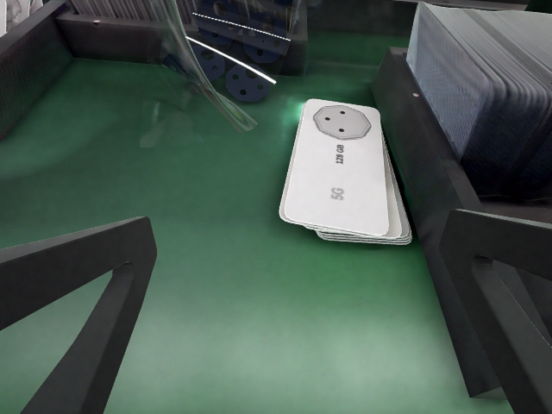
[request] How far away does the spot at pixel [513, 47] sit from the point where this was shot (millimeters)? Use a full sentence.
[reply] In this image, the depth of the spot at pixel [513, 47] is roughly 224 mm.
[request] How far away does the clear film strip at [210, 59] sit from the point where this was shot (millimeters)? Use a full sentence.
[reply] In this image, the depth of the clear film strip at [210, 59] is roughly 335 mm.
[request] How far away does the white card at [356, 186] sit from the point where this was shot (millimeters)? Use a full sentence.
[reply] In this image, the depth of the white card at [356, 186] is roughly 232 mm.
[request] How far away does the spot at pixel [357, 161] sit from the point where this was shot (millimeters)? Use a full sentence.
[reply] In this image, the depth of the spot at pixel [357, 161] is roughly 251 mm.
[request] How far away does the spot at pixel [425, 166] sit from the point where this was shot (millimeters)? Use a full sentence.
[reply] In this image, the depth of the spot at pixel [425, 166] is roughly 233 mm.
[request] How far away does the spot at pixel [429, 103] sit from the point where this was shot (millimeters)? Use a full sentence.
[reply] In this image, the depth of the spot at pixel [429, 103] is roughly 273 mm.
